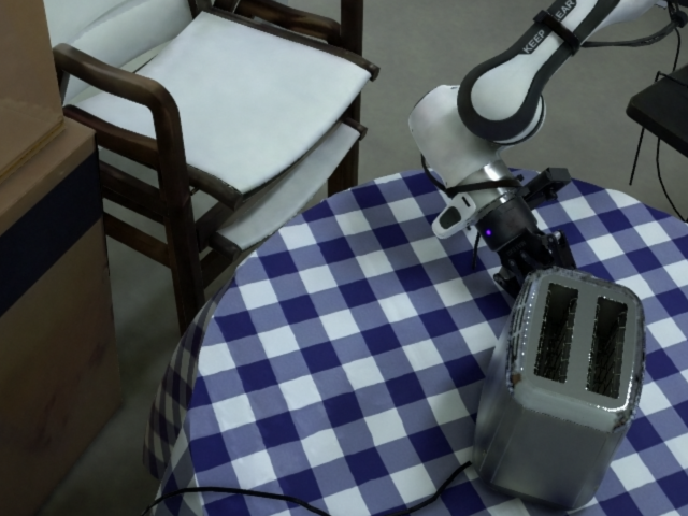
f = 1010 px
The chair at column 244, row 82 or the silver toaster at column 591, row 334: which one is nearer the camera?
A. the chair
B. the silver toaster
B
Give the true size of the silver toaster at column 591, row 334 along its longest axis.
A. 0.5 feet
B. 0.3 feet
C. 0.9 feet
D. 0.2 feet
C
